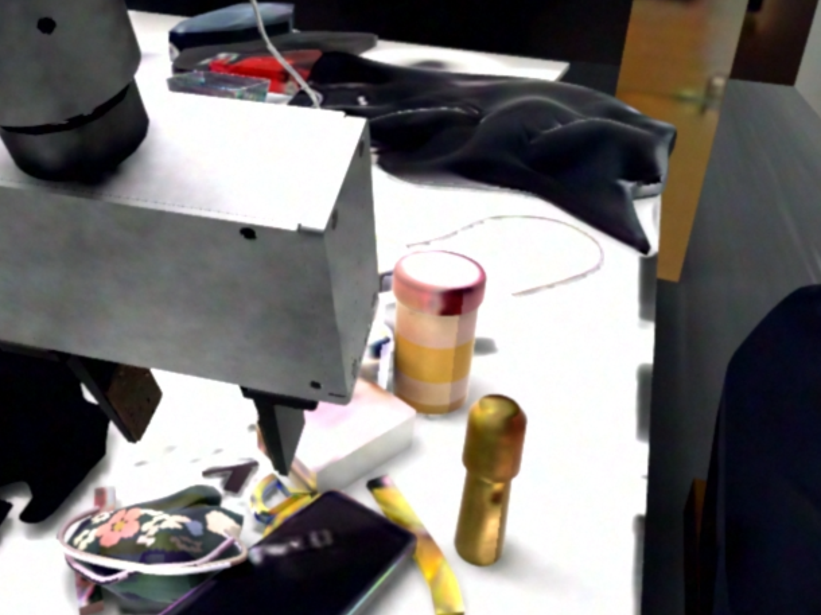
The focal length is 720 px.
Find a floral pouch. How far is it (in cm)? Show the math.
Position in the image: (111, 544)
Edges: (144, 502), (166, 601)
Apparent span = √((166 − 144)² + (601 − 502)²) = 101 px
True span ≈ 6.0 cm
Depth = focal length × true span ÷ apparent span = 720 × 6.0 ÷ 101 = 42.8 cm
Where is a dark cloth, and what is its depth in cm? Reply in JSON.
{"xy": [530, 119], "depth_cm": 130.9}
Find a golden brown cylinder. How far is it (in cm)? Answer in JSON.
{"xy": [485, 528], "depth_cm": 45.2}
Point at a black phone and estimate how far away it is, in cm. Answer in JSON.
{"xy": [314, 560], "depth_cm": 43.7}
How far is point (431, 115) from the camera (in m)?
1.310
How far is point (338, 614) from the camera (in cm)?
40.3
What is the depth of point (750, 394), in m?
1.192
